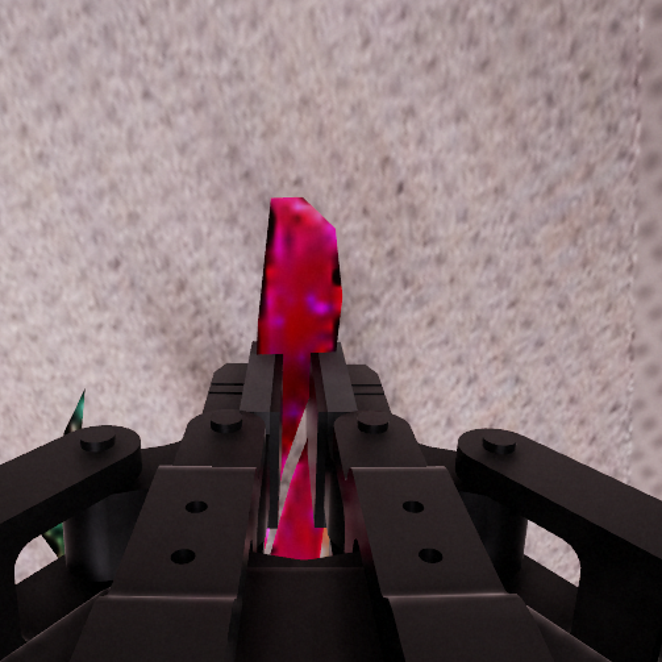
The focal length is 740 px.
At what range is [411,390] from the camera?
22.1 cm

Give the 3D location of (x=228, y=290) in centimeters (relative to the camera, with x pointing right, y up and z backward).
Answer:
(-2.9, 1.1, -20.7)

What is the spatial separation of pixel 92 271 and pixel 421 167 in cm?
9.4

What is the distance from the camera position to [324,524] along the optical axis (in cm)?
12.9

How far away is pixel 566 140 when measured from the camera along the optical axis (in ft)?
0.646

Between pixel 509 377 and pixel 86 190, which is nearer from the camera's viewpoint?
pixel 86 190

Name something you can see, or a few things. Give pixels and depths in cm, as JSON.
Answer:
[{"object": "colourful strips", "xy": [292, 271], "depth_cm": 14.1}]

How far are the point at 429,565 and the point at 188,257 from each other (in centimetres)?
14.3

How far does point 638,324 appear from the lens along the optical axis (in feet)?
0.713

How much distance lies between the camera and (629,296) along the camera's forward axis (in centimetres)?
21.4

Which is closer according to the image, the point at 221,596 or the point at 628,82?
the point at 221,596

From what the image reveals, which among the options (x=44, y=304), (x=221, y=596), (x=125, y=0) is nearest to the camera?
(x=221, y=596)

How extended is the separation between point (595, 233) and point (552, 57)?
49 millimetres

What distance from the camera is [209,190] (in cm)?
19.6

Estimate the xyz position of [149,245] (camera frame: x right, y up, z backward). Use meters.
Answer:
(-0.050, 0.023, -0.201)

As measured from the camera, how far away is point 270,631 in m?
0.074

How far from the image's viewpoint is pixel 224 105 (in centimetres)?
18.9

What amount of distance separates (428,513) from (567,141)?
14.3cm
